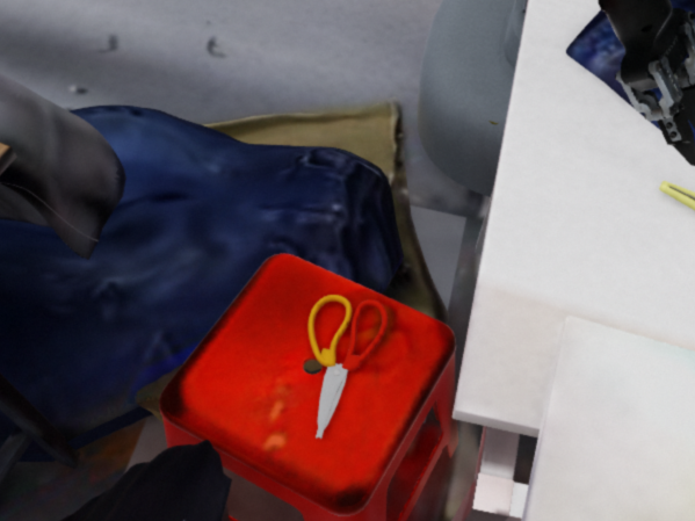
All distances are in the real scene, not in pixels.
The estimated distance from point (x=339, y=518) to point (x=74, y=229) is 0.43 metres.
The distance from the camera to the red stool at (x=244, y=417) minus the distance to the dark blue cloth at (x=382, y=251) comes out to -0.55 metres.
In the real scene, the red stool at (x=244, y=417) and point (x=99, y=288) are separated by 0.52 metres, point to point.
